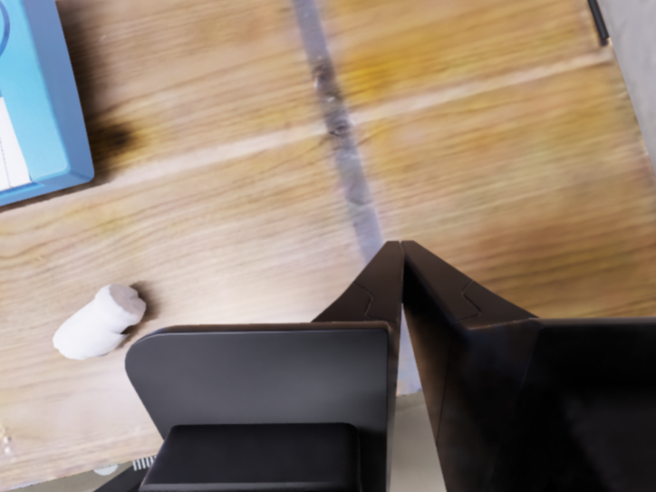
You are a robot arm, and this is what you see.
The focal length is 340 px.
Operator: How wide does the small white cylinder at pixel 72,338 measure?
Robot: About 3.6 cm
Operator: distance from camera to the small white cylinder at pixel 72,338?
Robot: About 24.4 cm
